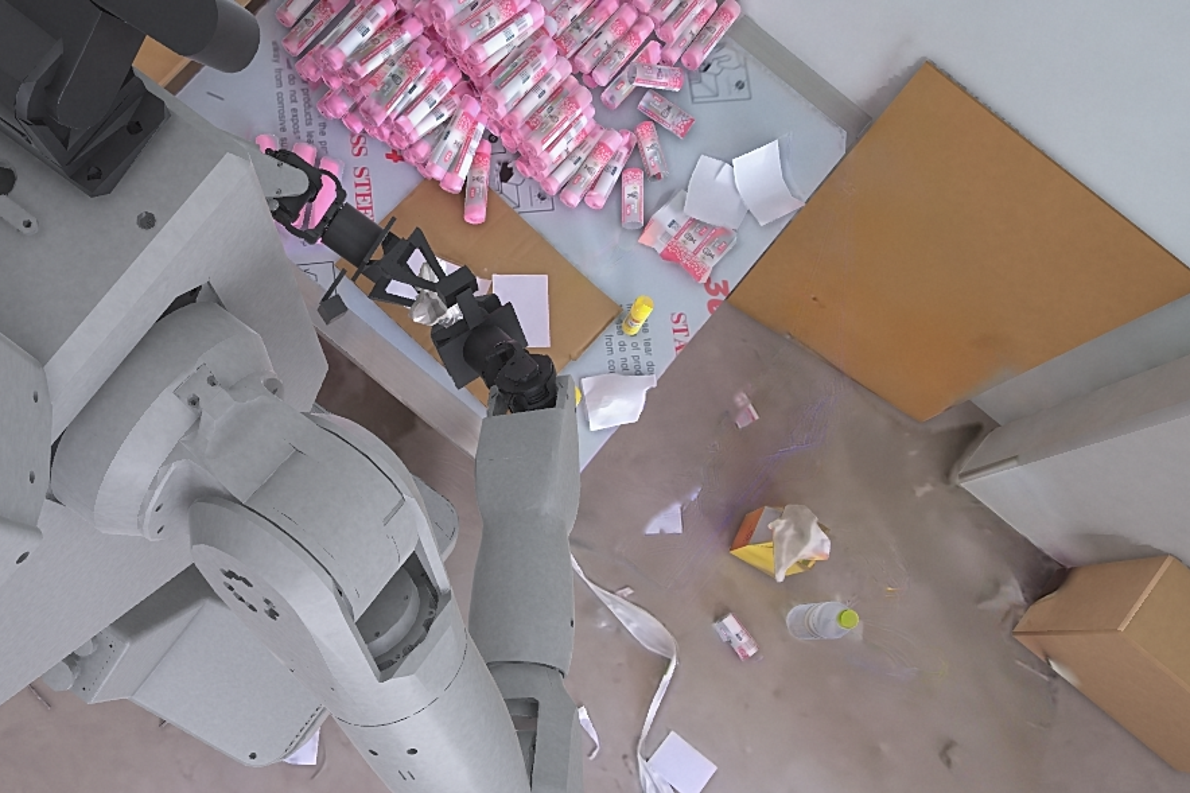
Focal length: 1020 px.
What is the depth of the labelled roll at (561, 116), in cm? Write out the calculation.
Physical size ≈ 12.3 cm
Endpoints: (526, 151), (588, 90)
Size in the image = sqrt((588 - 526)^2 + (151 - 90)^2) = 87 px
Depth = focal length * physical size / size in the image = 1020 * 12.3 / 87 = 144.2 cm
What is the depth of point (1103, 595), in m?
1.750
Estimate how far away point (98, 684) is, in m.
1.189
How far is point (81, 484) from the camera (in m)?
0.579
